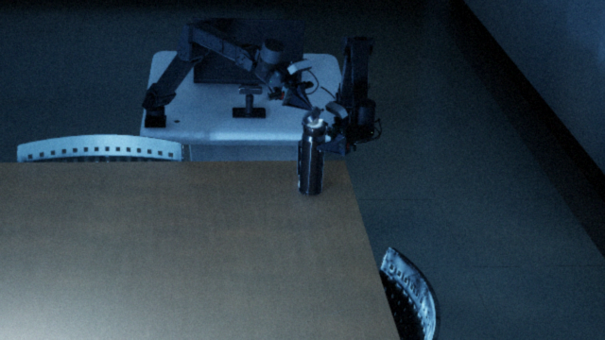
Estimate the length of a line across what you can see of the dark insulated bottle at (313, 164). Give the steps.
Physical span: about 6.5 cm
Endpoints: (299, 163), (323, 165)
Span in pixels = sqrt((323 - 299)^2 + (165 - 163)^2) = 24 px
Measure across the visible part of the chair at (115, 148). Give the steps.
Physical span: about 48.0 cm
Endpoints: (18, 148), (183, 148)
Span in pixels = 183 - 18 = 165 px
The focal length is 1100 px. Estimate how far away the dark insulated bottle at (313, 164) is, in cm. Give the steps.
Distance = focal length * physical span / span in pixels = 1100 * 6.5 / 24 = 297.9 cm
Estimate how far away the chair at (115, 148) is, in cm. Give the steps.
Distance = focal length * physical span / span in pixels = 1100 * 48.0 / 165 = 320.0 cm
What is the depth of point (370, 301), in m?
2.564
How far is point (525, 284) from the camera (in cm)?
415.7
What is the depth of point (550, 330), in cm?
387.2
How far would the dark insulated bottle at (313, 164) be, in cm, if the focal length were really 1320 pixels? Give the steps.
Distance = focal length * physical span / span in pixels = 1320 * 6.5 / 24 = 357.5 cm
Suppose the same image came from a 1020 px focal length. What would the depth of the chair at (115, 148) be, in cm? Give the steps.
Distance = focal length * physical span / span in pixels = 1020 * 48.0 / 165 = 296.7 cm
